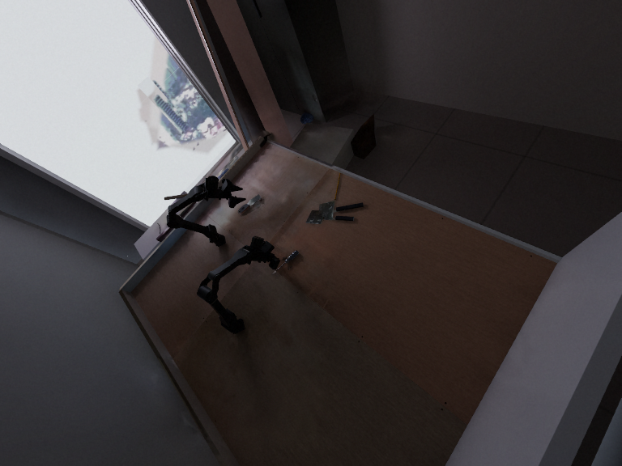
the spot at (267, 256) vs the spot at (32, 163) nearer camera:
The spot at (267, 256)
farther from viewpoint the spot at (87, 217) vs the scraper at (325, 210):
The spot at (87, 217)
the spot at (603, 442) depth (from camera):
107cm
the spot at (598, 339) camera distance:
52cm
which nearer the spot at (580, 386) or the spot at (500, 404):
The spot at (580, 386)
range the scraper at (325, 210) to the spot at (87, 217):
191cm
